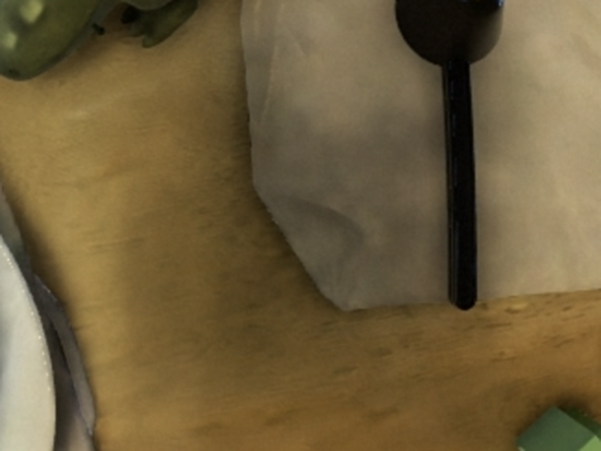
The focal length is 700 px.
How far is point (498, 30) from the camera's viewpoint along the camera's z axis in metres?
0.207

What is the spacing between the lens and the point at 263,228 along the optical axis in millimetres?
219

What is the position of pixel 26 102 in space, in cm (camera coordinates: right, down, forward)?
(-8.7, -3.9, 20.7)

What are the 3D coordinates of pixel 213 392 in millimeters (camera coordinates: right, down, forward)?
(-28, 54, 221)

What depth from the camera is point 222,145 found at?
0.706 feet

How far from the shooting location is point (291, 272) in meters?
0.221

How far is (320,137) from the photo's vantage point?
216 mm

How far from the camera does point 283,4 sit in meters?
0.212

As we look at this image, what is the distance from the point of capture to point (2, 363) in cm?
19.2

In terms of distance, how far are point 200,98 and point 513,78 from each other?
0.103 meters

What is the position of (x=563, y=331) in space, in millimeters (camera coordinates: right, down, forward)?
(93, 38, 234)

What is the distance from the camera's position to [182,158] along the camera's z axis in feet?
0.702

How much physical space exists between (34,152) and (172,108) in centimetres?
4.7

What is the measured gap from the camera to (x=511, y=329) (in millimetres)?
231
